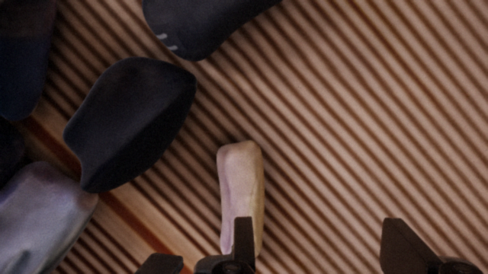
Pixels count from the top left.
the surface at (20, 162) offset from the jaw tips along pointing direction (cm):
8
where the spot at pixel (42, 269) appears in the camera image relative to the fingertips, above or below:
below
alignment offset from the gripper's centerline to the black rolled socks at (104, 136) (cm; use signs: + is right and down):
-10, -3
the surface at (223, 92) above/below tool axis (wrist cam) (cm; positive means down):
-5
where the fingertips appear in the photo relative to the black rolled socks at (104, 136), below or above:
below
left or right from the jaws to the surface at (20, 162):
left
